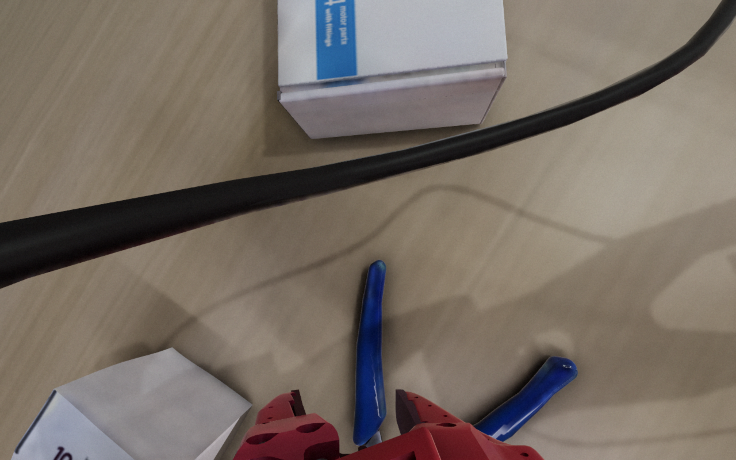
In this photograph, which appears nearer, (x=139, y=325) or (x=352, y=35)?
(x=352, y=35)

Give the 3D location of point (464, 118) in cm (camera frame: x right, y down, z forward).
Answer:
(4.8, -5.6, 15.3)

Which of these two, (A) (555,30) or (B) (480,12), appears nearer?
(B) (480,12)

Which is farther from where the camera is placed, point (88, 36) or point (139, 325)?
point (88, 36)

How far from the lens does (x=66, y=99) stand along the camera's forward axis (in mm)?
201

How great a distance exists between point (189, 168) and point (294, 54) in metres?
0.100

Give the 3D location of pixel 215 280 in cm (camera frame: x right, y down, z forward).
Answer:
(-8.7, 2.9, 17.6)

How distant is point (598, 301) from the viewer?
0.147 meters

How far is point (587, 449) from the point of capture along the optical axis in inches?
5.60

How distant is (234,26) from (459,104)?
0.490 feet

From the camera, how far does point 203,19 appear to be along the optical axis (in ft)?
0.628

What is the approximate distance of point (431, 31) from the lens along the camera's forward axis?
0.403 feet

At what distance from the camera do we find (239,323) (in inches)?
6.74

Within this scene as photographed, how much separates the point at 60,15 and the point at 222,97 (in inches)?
5.49

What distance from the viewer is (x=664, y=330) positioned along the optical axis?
142 mm

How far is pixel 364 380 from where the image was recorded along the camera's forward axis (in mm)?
149

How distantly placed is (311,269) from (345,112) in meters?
0.083
